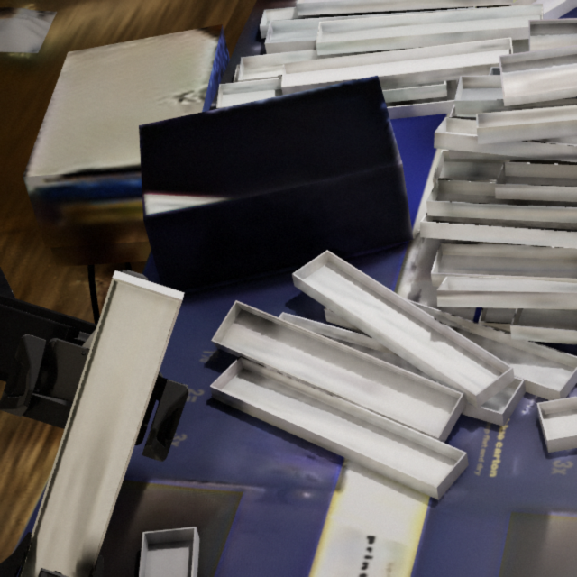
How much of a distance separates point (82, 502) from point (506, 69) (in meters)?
0.821

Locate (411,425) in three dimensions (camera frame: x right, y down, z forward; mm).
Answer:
(127, 141, 1789)

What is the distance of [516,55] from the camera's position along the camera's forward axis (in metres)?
1.923

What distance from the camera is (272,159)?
2.018 m

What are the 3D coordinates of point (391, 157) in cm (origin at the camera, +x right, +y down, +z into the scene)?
(11.8, -15.1, 198.4)

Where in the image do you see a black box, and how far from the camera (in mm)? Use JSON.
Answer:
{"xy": [315, 149], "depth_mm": 2019}

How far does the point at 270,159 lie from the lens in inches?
79.47

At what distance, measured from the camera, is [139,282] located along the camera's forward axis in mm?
1290

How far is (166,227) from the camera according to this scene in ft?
6.493

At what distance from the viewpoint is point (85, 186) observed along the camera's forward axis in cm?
255.5

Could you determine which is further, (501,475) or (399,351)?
(399,351)

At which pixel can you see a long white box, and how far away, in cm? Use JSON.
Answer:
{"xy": [104, 427], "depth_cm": 133.4}

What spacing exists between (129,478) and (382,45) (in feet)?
2.483

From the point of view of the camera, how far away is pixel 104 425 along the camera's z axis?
1333 millimetres

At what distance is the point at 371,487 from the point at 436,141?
0.407 m

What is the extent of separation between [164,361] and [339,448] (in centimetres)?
26.5

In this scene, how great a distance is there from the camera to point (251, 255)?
2.023 metres

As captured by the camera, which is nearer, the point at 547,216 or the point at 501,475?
the point at 501,475

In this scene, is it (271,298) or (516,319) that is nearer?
(516,319)
